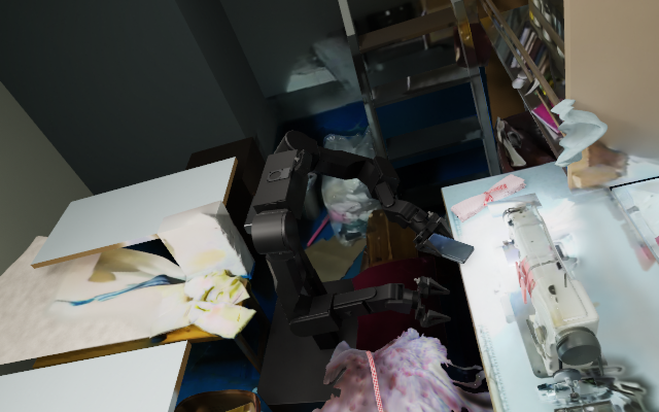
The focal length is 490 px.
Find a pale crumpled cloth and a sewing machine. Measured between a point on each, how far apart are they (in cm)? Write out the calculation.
Pale crumpled cloth: at (196, 306), depth ≈ 215.0 cm
Sewing machine: at (579, 349), depth ≈ 108.9 cm
Difference in the image plane ≈ 113.5 cm
Depth difference = 215.0 - 108.9 = 106.1 cm
Distance = √(difference in the image plane² + depth difference²) = √(113.5² + 106.1²) = 155.4 cm
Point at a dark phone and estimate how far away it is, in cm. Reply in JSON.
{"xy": [449, 245], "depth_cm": 165.1}
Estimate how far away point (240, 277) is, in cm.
231.0
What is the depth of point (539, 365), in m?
1.285
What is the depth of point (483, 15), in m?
2.784
